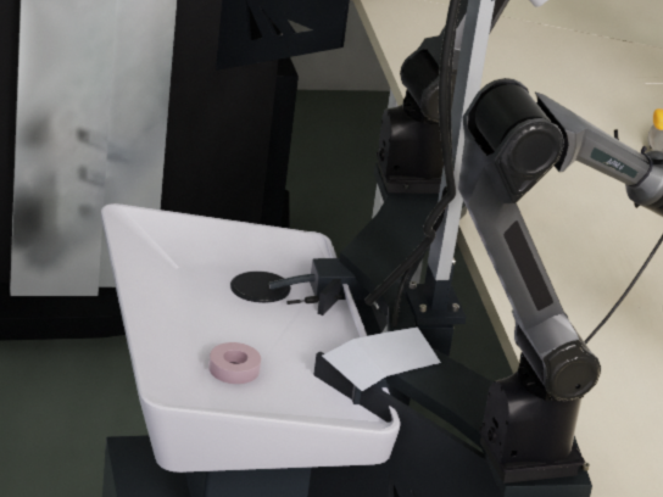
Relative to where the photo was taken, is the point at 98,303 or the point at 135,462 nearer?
the point at 135,462

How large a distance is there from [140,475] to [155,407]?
0.394 m

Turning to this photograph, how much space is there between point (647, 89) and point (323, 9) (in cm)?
55.8

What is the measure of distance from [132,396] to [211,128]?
0.486 meters

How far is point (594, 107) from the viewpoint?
2.985m

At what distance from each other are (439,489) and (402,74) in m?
0.616

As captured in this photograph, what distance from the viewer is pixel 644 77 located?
3093 millimetres

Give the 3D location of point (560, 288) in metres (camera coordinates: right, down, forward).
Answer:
(0.287, 0.050, 2.541)

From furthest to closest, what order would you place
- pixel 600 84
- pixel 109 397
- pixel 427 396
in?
pixel 109 397 > pixel 600 84 > pixel 427 396

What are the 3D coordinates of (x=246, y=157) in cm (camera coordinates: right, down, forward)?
(-15.0, -16.0, 358.1)

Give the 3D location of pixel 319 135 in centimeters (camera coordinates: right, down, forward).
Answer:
(-2.5, -24.5, 440.6)

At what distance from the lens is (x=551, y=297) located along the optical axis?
6.715ft

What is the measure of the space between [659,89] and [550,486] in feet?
3.504

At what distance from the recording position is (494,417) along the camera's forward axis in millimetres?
2148

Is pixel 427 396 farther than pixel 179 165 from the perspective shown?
No

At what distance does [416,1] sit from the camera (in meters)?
3.236

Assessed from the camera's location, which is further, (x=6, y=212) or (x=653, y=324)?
(x=6, y=212)

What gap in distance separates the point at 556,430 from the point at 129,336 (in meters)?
0.491

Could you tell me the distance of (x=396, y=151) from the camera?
262.5cm

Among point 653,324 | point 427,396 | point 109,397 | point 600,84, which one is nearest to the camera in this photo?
point 427,396

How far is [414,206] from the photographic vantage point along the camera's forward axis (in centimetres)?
262.9

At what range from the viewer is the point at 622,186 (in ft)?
9.140

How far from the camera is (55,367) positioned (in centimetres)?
356.3
